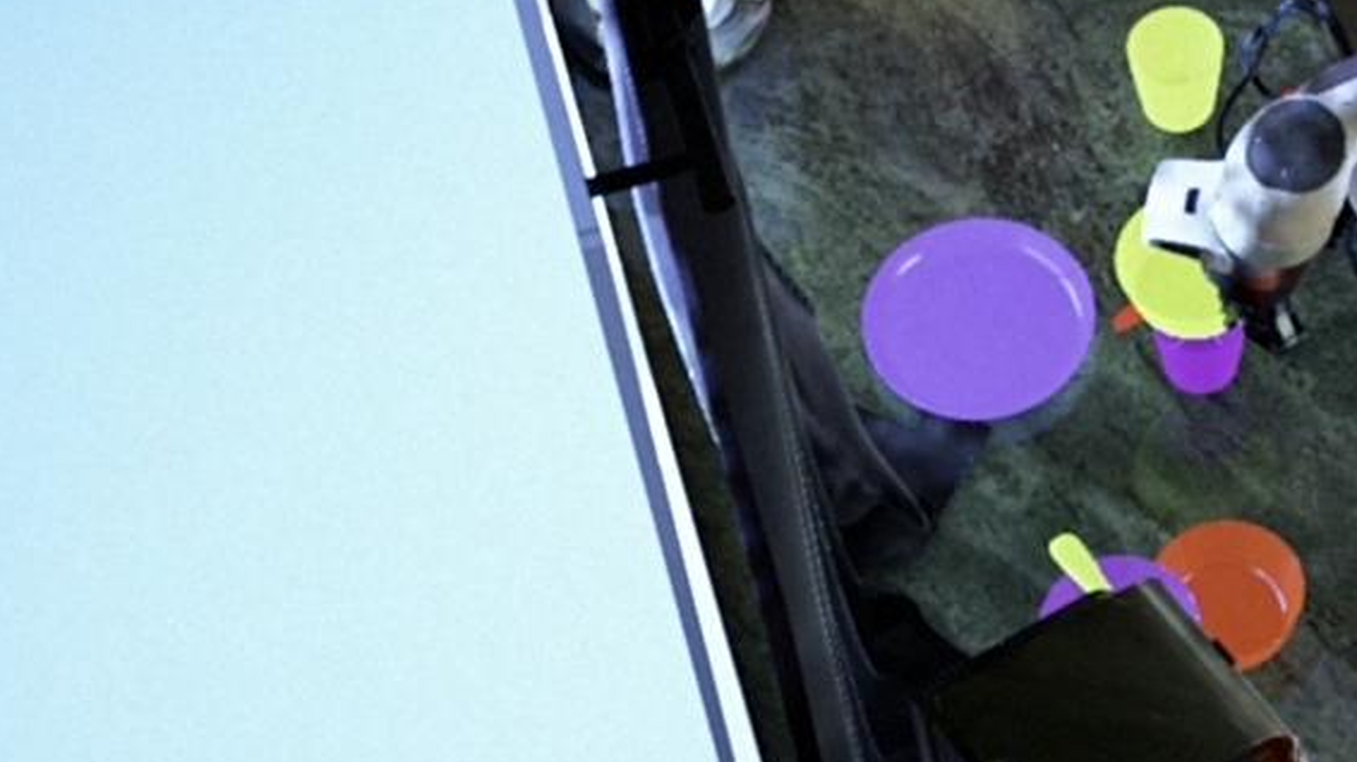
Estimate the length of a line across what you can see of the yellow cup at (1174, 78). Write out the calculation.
Actual size ≈ 10.1 cm
Edge pixels: (1174, 7), (1174, 131)
Size in pixels = 131 - 7 = 124 px
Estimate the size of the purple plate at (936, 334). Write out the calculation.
Actual size ≈ 18.6 cm
Edge pixels: (863, 318), (1095, 318)
Size in pixels = 1095 - 863 = 232 px
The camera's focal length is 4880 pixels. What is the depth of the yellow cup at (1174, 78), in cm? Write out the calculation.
Distance from the camera = focal length × actual size / size in pixels = 4880 × 10.1 / 124 = 397.5 cm
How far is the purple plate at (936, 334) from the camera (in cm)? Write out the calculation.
Distance from the camera = focal length × actual size / size in pixels = 4880 × 18.6 / 232 = 391.2 cm
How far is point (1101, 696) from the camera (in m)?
3.32
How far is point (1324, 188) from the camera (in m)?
3.38
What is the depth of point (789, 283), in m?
3.70
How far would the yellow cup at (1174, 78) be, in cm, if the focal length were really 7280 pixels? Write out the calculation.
Distance from the camera = focal length × actual size / size in pixels = 7280 × 10.1 / 124 = 593.0 cm
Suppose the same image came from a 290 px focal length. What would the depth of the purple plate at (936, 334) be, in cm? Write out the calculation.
Distance from the camera = focal length × actual size / size in pixels = 290 × 18.6 / 232 = 23.2 cm
